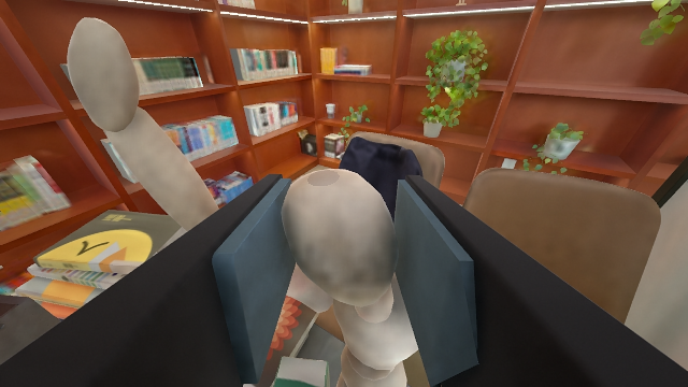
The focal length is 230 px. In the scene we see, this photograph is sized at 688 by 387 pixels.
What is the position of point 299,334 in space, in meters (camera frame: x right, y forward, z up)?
(-0.070, 0.353, -0.221)

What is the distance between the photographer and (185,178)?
75 mm

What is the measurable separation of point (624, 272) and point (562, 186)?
0.252 meters

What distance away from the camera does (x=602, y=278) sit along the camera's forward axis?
584 millimetres

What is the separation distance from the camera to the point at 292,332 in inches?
14.00

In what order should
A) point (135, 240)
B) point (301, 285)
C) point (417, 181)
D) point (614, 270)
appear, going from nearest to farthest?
point (417, 181) → point (301, 285) → point (135, 240) → point (614, 270)

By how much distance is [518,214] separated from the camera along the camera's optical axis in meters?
0.633

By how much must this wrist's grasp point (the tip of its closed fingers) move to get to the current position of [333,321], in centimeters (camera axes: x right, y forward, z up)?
(-3.3, 66.4, -41.0)

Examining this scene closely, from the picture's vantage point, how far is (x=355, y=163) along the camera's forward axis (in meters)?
0.839

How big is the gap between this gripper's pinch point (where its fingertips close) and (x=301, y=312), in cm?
37.2

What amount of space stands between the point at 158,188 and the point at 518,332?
0.300ft

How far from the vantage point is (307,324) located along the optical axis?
366 mm

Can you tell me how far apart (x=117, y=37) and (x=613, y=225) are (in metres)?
0.888

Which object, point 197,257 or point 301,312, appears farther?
point 301,312

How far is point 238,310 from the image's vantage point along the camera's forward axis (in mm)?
35

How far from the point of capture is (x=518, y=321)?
24 mm

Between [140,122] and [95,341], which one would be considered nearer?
[95,341]

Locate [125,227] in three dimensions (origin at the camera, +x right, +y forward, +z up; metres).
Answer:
(-0.460, 0.474, -0.071)

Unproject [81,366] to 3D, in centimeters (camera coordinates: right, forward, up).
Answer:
(-2.0, 1.7, -1.3)

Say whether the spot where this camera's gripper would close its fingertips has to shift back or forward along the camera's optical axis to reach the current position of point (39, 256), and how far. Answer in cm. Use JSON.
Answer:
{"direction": "forward", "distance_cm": 33.2}

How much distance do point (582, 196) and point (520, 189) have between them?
12.9 centimetres

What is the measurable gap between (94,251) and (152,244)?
9.7 centimetres

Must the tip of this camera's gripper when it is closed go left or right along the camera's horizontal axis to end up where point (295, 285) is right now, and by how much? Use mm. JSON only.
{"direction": "left", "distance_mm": 19}

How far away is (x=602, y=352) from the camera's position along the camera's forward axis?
0.019 m

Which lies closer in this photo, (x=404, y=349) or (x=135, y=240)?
(x=404, y=349)

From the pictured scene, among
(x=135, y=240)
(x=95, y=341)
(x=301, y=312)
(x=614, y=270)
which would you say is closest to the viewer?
(x=95, y=341)
